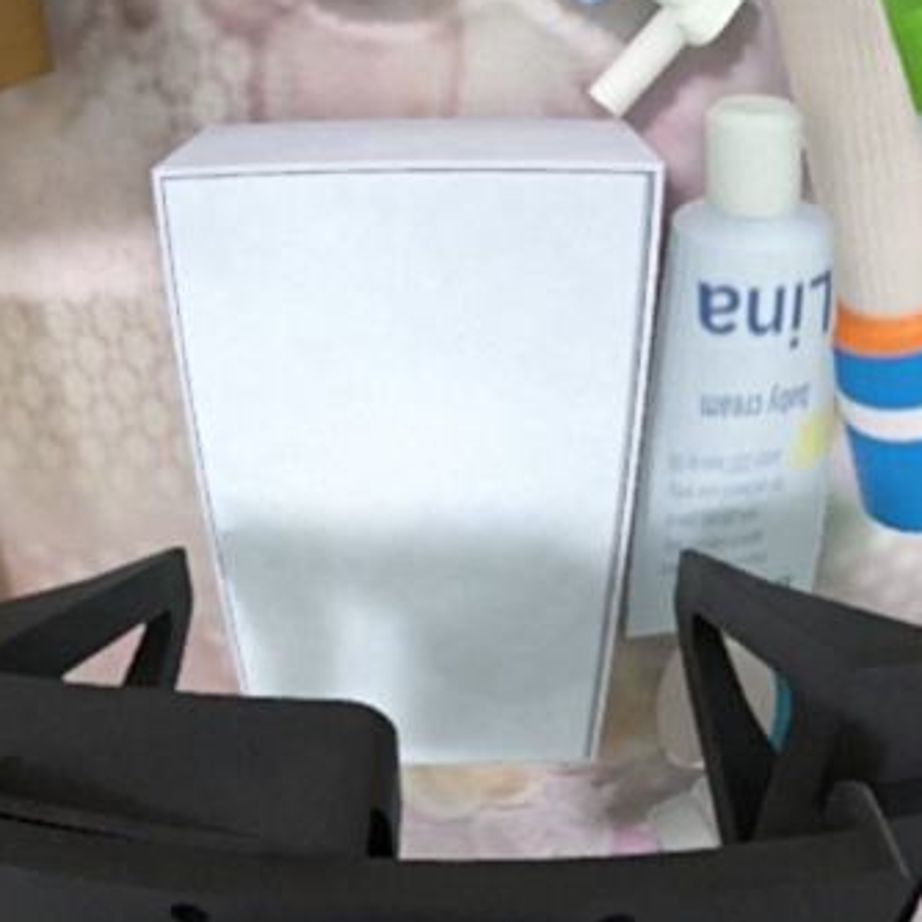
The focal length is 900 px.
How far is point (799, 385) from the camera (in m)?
0.189
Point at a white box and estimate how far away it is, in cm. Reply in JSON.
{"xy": [398, 338], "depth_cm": 16.8}
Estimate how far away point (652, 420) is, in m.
0.205
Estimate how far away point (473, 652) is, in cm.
20.6
